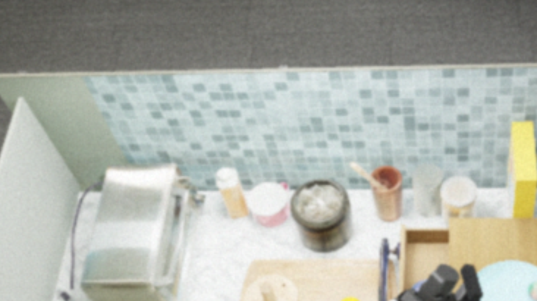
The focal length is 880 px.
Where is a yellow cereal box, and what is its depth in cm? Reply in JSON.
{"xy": [523, 185], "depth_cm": 222.5}
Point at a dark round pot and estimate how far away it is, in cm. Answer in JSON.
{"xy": [322, 235], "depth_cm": 238.6}
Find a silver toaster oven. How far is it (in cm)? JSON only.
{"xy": [135, 265], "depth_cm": 224.0}
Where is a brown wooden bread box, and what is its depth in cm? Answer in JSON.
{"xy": [429, 247], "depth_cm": 243.2}
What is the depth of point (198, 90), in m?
2.250
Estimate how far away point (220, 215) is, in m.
2.559
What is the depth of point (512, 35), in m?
3.812
